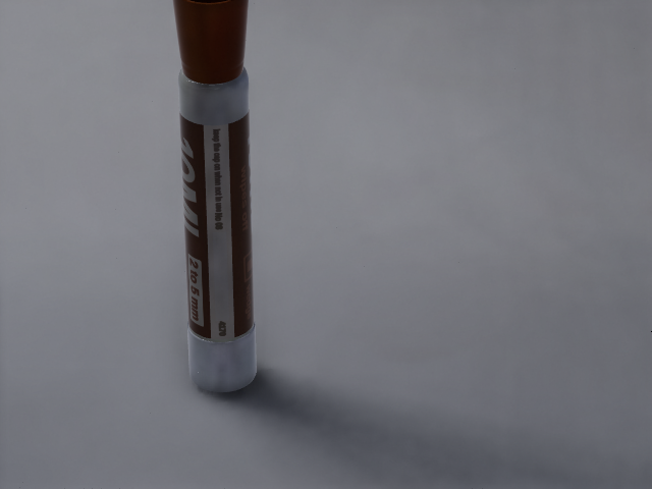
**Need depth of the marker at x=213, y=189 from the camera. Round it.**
23 inches

